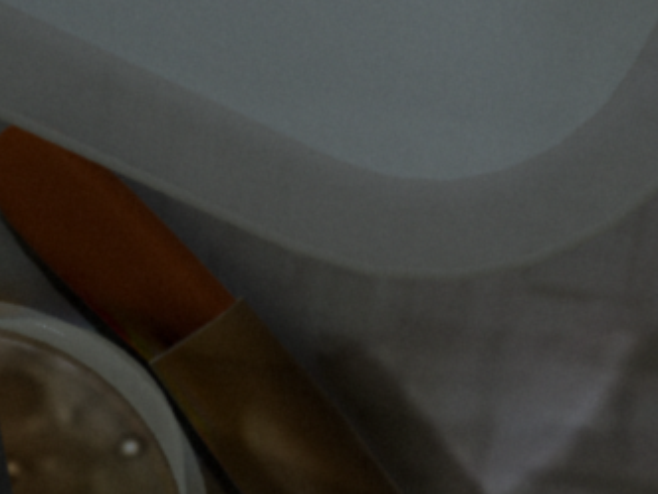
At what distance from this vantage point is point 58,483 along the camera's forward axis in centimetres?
14.0

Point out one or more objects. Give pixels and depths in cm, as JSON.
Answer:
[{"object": "orange-tipped brown stick", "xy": [333, 493], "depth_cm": 14.8}]

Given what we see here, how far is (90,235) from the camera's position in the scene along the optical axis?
0.151m

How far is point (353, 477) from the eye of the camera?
0.149 metres

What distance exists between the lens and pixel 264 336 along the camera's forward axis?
0.150 meters

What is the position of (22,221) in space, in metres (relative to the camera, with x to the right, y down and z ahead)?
(-0.039, -0.003, 0.153)

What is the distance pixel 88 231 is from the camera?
15.1 centimetres

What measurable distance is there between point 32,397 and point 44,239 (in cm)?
2.3

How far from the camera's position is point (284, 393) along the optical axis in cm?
14.8

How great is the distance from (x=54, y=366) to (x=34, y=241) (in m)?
0.021

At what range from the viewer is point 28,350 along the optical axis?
14.0 centimetres

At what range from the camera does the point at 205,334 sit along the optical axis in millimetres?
146

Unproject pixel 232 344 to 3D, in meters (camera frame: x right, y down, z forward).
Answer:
(-0.012, 0.012, 0.147)
